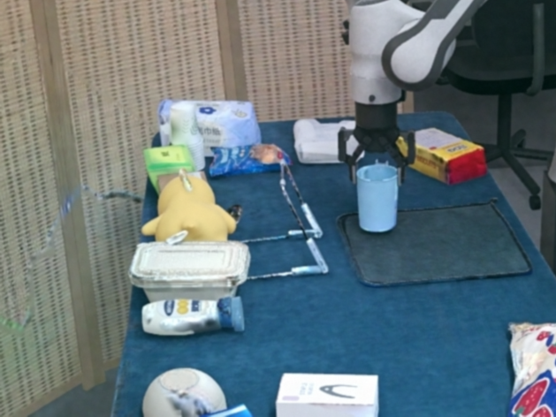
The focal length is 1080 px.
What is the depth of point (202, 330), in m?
1.651
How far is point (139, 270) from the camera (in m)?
1.717
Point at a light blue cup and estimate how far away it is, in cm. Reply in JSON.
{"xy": [369, 178], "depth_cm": 197.3}
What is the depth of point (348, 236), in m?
1.958
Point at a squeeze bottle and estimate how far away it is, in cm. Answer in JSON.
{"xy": [161, 318], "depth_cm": 163.5}
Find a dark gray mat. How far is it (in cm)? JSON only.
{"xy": [461, 233], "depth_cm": 195.4}
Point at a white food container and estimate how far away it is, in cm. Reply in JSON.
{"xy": [229, 262], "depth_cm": 173.7}
